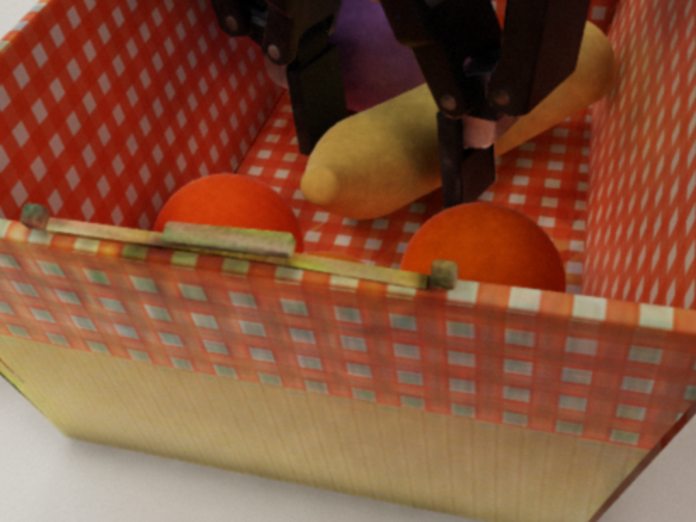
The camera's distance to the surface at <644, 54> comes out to 30.2 centimetres.
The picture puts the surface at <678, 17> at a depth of 27.0 centimetres.
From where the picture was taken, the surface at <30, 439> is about 27.7 centimetres away.
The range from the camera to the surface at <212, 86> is 35.1 centimetres.
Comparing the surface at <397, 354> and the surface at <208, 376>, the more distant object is the surface at <208, 376>.
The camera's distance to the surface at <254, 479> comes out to 26.4 centimetres.
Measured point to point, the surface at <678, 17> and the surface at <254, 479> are 16.9 centimetres apart.
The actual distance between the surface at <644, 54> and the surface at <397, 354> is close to 16.1 centimetres.
